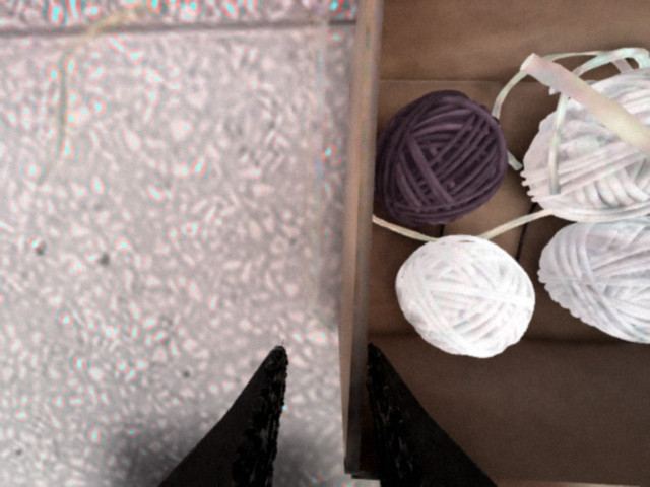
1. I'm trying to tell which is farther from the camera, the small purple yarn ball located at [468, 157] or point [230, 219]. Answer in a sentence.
Point [230, 219] is farther.
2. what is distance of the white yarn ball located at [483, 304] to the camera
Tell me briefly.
Around 108 mm.
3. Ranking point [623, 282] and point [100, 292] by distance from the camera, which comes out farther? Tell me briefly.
Point [100, 292], I'd say.
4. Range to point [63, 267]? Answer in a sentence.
Its depth is about 186 mm.
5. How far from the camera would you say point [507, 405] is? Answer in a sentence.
It's about 109 mm away.
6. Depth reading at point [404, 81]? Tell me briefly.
About 164 mm.
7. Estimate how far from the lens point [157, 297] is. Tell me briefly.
Looks like 186 mm.
